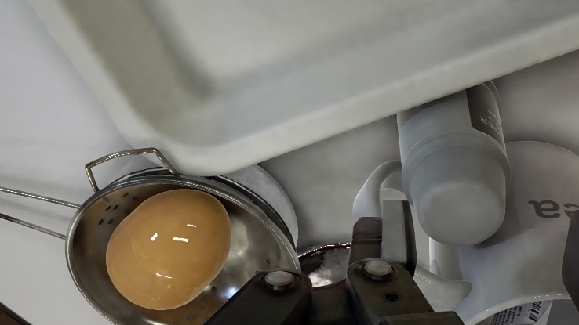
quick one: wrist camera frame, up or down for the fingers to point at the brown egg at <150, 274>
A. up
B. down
B
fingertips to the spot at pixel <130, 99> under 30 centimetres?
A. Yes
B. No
A
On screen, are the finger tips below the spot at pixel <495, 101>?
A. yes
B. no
A
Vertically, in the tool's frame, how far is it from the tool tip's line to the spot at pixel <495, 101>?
Up: 1.4 centimetres
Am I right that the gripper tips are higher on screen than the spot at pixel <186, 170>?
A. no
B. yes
A
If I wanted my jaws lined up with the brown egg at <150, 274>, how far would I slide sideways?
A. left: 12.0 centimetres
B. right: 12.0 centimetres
A
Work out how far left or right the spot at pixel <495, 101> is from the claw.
Right: 1.7 centimetres
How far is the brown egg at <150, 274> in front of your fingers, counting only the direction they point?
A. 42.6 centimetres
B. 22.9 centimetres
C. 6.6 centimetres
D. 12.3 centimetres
C
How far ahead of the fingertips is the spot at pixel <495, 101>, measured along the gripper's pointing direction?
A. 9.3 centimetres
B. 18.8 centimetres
A
